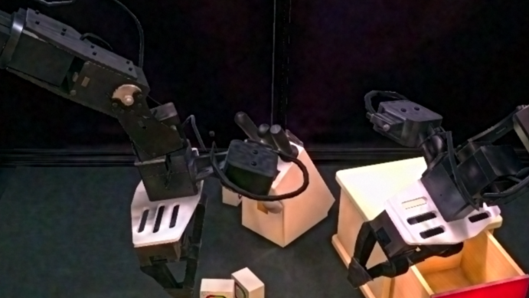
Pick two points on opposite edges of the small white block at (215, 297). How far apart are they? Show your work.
Real size: about 3.9 cm
Edges: (199, 297), (234, 297)
Size in pixels = 234 - 199 = 35 px
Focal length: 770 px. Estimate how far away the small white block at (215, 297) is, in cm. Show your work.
Depth = focal length * real size / size in pixels = 770 * 3.9 / 35 = 85.8 cm
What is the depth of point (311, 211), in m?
1.000
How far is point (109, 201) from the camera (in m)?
1.046
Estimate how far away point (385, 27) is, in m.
1.060
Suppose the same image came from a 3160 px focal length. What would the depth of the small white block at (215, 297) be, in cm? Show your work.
Depth = focal length * real size / size in pixels = 3160 * 3.9 / 35 = 352.1 cm
